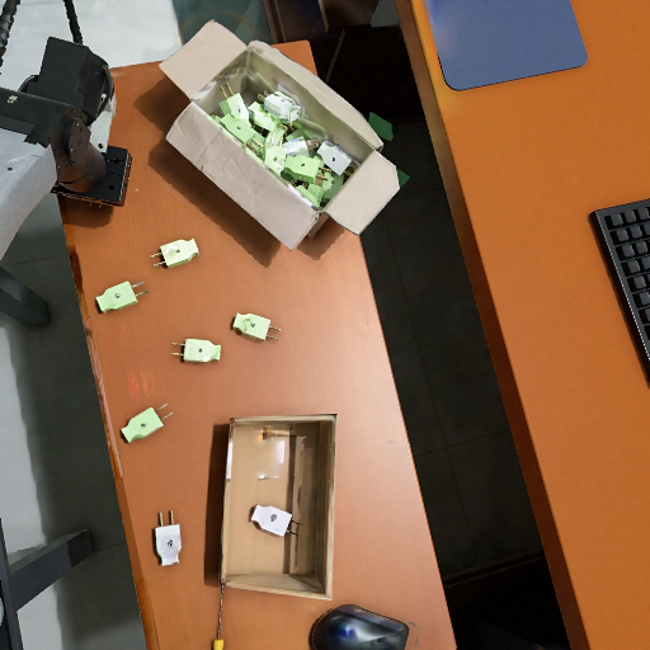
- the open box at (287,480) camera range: 0.779 meters.
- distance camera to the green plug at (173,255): 0.808 meters.
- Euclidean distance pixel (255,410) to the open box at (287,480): 0.096 meters.
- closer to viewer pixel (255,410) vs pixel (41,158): Pixel (41,158).
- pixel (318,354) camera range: 0.829 meters.
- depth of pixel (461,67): 0.739 meters.
